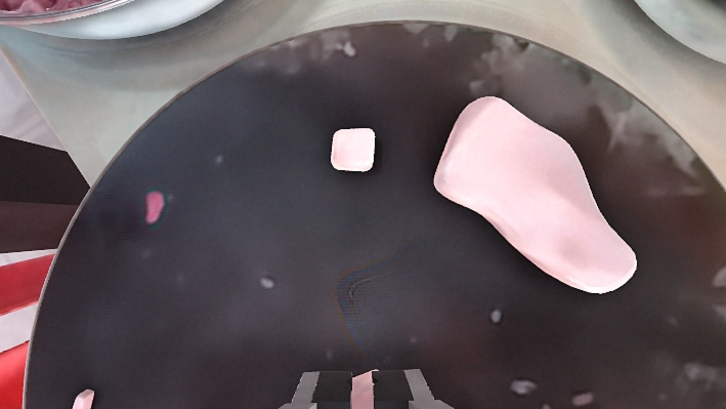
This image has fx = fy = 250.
Is the pale pink cube at 350,156 within a radius of 20 centimeters around the gripper fingertips?
A: Yes
B: No
A: Yes
Sideways, where's the small pink scrap at 82,401 compared to the fingertips?
A: left by 10.8 centimeters
B: right by 10.8 centimeters
A: left by 10.8 centimeters
In gripper-forward terms, how far away is the small pink scrap at 82,401 from the tips?
2.0 centimeters
